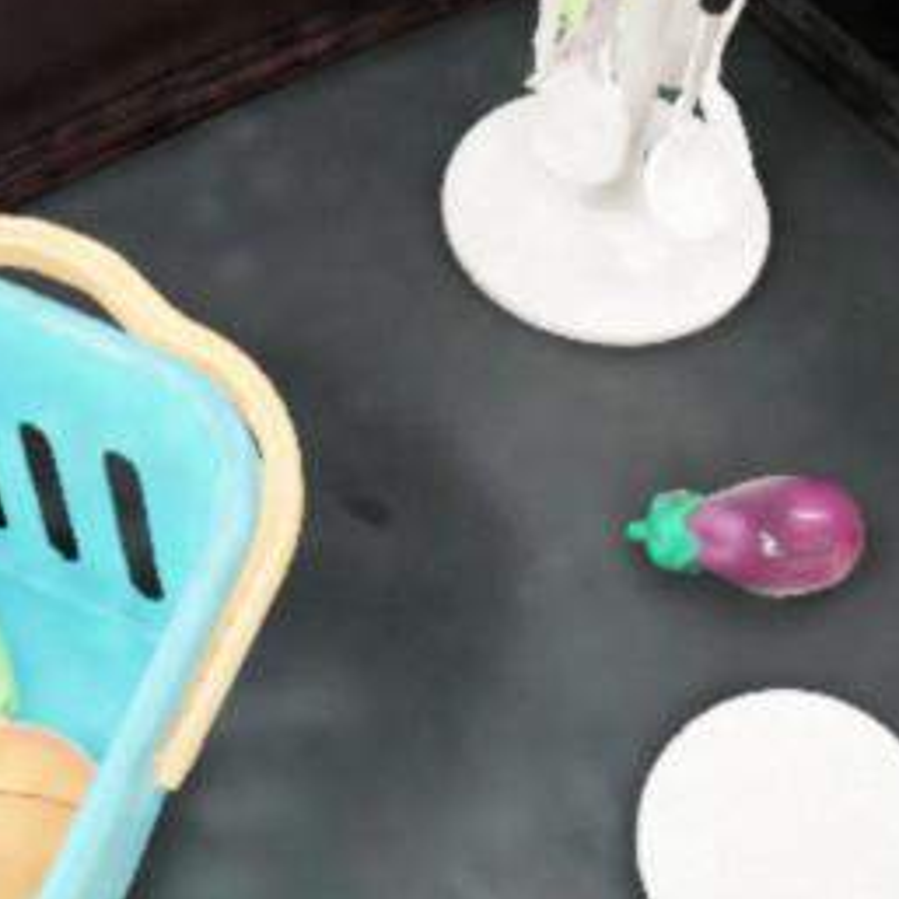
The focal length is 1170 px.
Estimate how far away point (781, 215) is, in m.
0.504
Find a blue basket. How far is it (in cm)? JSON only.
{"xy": [89, 673], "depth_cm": 34.7}
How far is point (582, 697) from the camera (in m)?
0.372
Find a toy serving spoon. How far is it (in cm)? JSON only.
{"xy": [568, 120], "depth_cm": 41.2}
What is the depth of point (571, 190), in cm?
46.6
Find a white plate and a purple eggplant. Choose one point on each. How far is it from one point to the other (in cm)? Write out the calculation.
White plate: pixel (827, 813), depth ≈ 35.6 cm
Purple eggplant: pixel (739, 533), depth ≈ 37.6 cm
Offset in the image plane ≈ 9.6 cm
Depth offset = 37.6 - 35.6 = 2.0 cm
Straight-line distance = √(offset in the image plane² + depth offset²) = √(9.6² + 2.0²) = 9.8 cm
